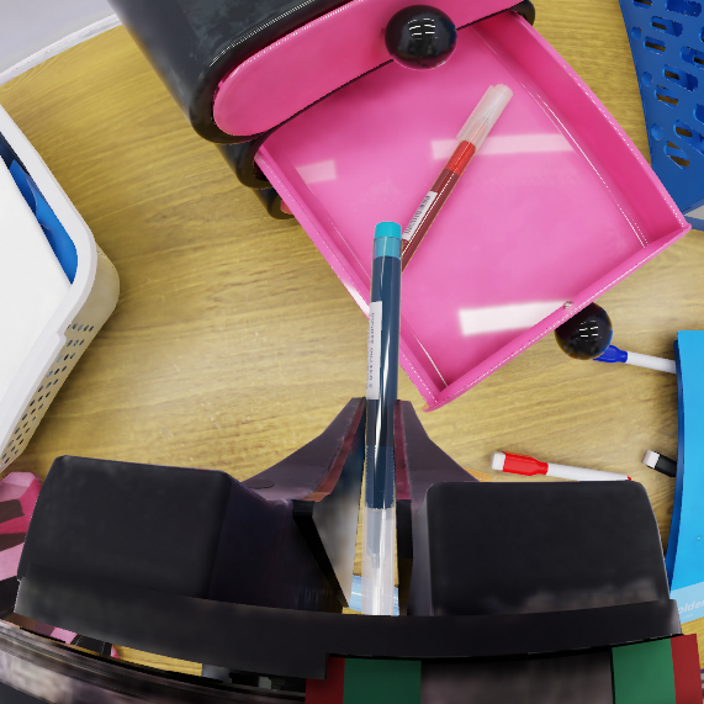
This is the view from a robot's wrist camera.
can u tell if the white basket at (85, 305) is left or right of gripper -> left
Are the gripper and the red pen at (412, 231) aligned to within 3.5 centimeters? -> yes
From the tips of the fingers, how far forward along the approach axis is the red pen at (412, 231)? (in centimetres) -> 11.4 centimeters
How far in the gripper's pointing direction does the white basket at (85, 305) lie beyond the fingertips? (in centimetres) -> 9.6 centimeters
